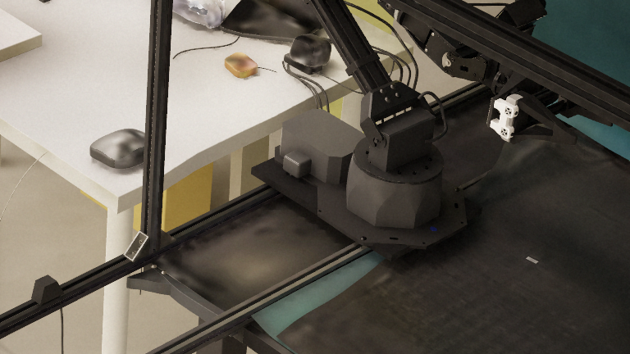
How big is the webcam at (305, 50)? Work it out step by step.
Physical span: about 6.5 cm
Opposite edges: (292, 43), (327, 63)
Apparent span = sqrt((327 - 292)^2 + (63 - 43)^2) = 40 px
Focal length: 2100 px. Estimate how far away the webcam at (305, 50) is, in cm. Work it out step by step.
Distance from the camera = focal length * physical span / apparent span = 2100 * 6.5 / 40 = 341.2 cm
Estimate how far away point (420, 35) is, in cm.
270.5
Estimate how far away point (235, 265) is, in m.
2.771
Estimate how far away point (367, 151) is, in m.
2.830
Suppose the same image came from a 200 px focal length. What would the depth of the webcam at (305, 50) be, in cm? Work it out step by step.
Distance from the camera = focal length * physical span / apparent span = 200 * 6.5 / 40 = 32.5 cm
